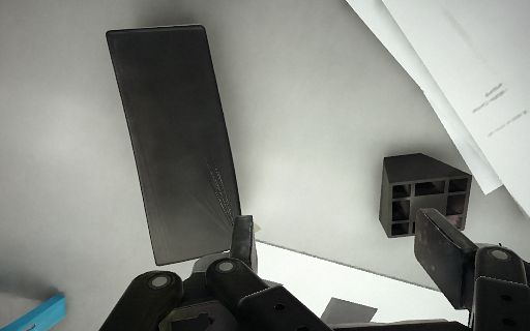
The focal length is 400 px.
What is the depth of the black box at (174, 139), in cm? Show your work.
True size: about 5.0 cm
Edges: (132, 149), (227, 128)
Apparent size = sqrt((227 - 132)^2 + (149 - 128)^2) = 97 px
Distance = focal length * true size / apparent size = 400 * 5.0 / 97 = 20.6 cm
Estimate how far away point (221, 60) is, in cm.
23.4
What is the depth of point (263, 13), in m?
0.223
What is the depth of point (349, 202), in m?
0.278
